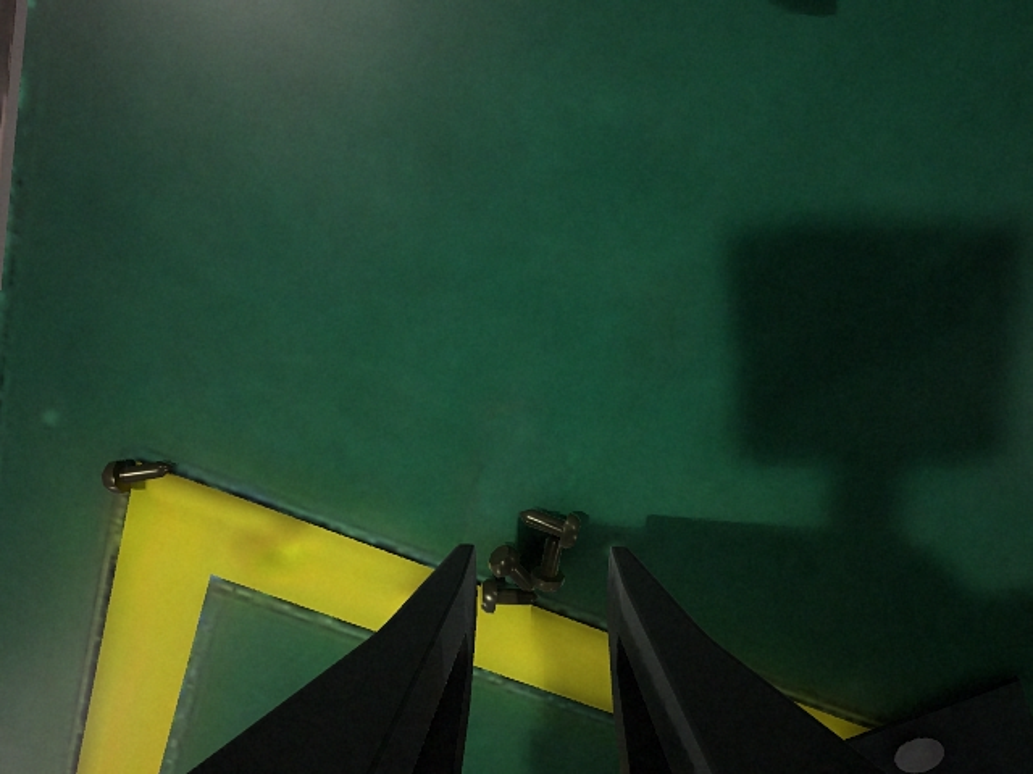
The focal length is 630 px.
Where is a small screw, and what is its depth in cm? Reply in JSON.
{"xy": [552, 524], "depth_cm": 12.7}
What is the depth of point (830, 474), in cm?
12.6
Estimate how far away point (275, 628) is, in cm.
14.5
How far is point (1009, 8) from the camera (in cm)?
9.5
